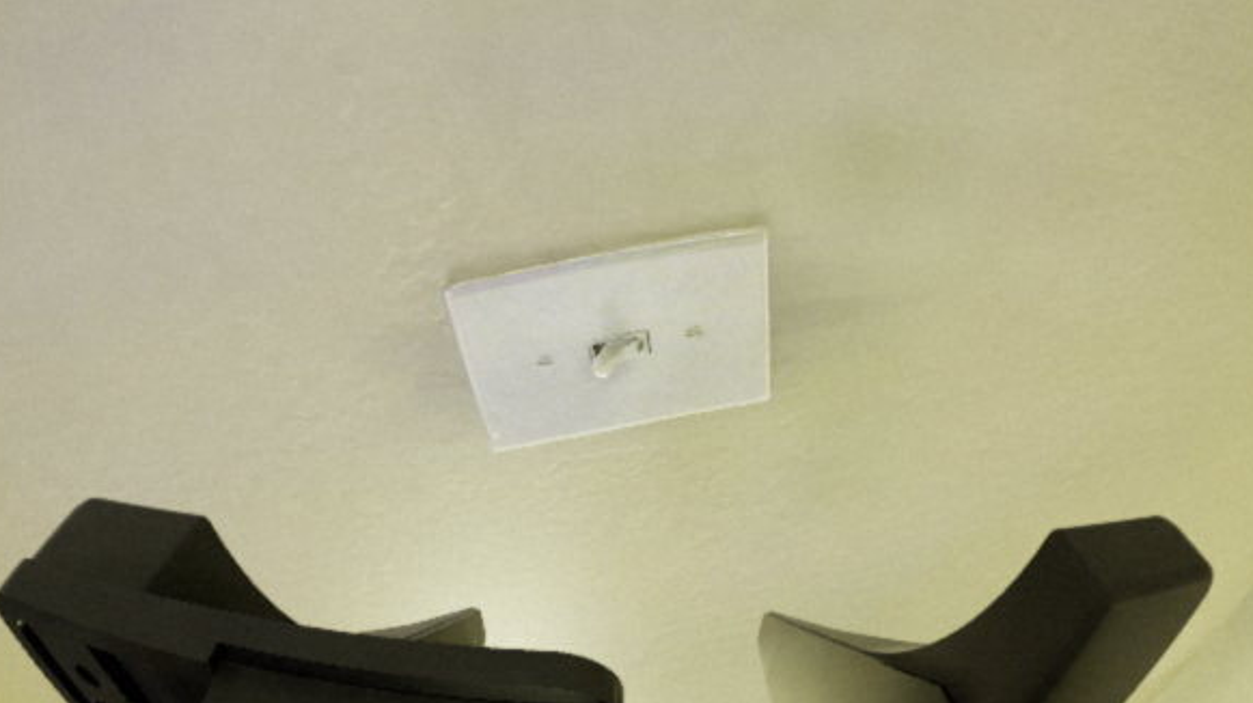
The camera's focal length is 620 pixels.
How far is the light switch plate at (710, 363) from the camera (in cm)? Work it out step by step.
Real size ≈ 12.2 cm
Opposite edges: (466, 368), (767, 310)
Apparent size = √((767 − 466)² + (368 − 310)²) = 307 px
Depth = focal length × real size / apparent size = 620 × 12.2 / 307 = 24.6 cm
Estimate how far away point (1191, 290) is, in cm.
29.6
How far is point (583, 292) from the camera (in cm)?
23.0
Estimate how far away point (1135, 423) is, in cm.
35.6
